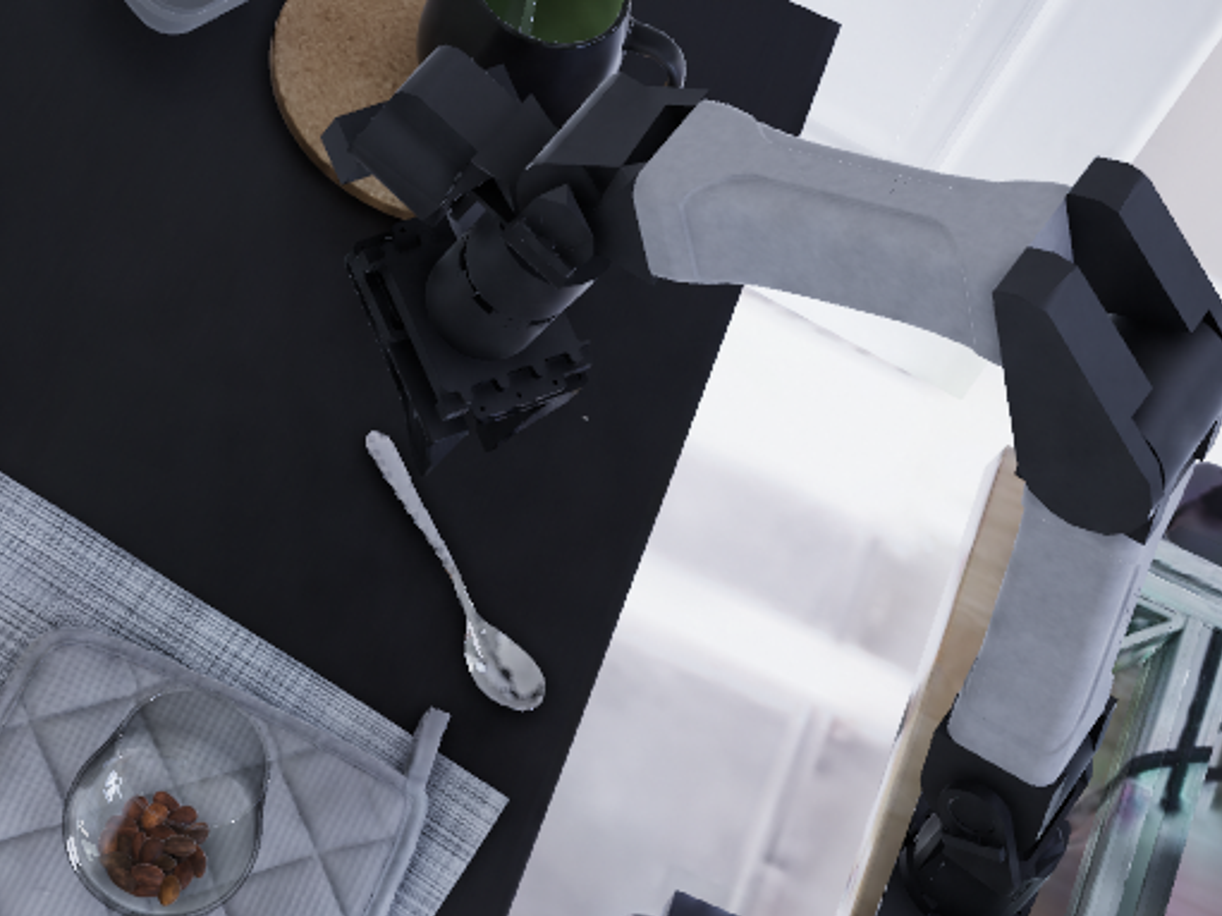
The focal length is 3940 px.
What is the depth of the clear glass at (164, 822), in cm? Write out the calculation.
Real size ≈ 11.0 cm
Edge pixels: (98, 899), (254, 720)
Apparent size = sqrt((254 - 98)^2 + (899 - 720)^2) = 237 px
Depth = focal length * real size / apparent size = 3940 * 11.0 / 237 = 182.9 cm
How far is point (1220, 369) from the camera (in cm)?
161.9
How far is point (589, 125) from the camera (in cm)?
168.9
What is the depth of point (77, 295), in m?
1.987
